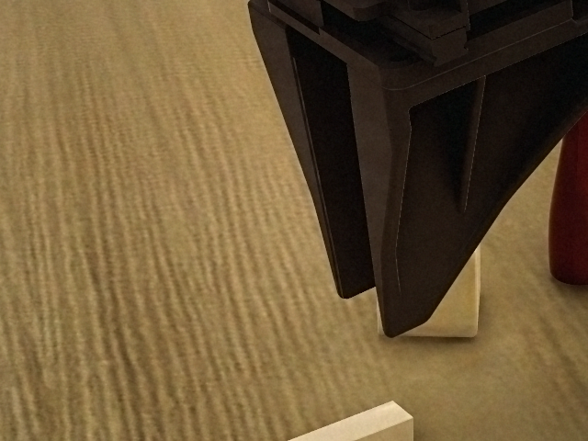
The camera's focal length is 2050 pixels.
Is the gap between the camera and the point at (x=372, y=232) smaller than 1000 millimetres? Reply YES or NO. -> YES
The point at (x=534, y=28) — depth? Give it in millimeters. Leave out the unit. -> 462
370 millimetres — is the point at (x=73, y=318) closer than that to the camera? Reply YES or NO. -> NO
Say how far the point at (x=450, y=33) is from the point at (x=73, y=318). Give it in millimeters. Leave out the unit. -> 218
